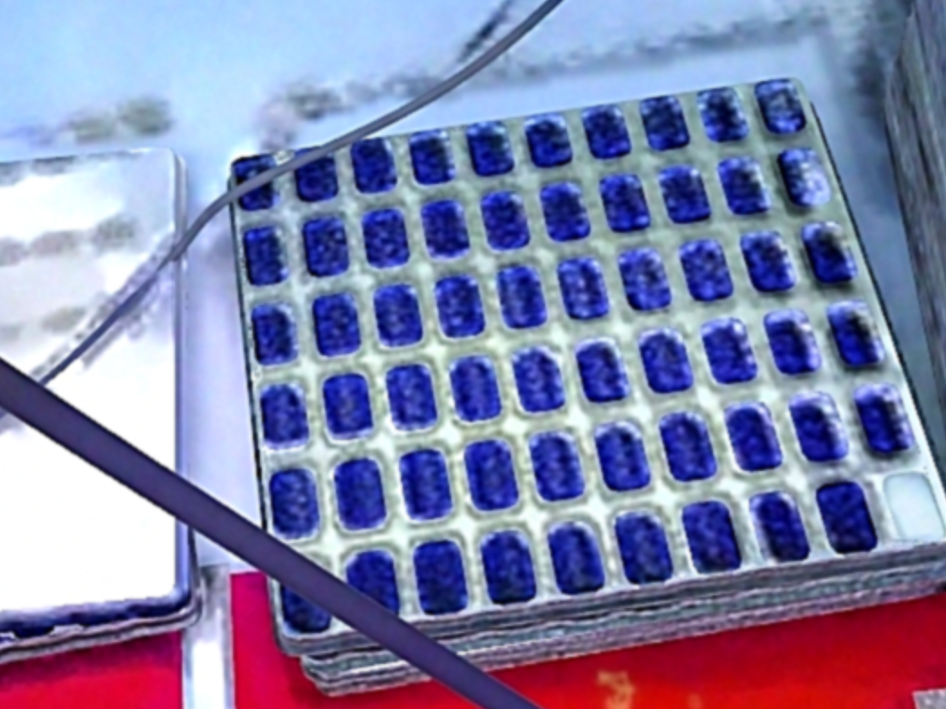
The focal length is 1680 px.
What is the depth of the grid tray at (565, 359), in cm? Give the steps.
Actual span ≈ 26.8 cm
Edge pixels: (249, 410), (884, 316)
Span in the image = √((884 - 249)² + (410 - 316)²) = 642 px
Depth = focal length × actual span / span in the image = 1680 × 26.8 / 642 = 70.1 cm
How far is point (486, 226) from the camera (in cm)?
74.0
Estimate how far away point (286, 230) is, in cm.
74.7
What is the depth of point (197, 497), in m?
0.314
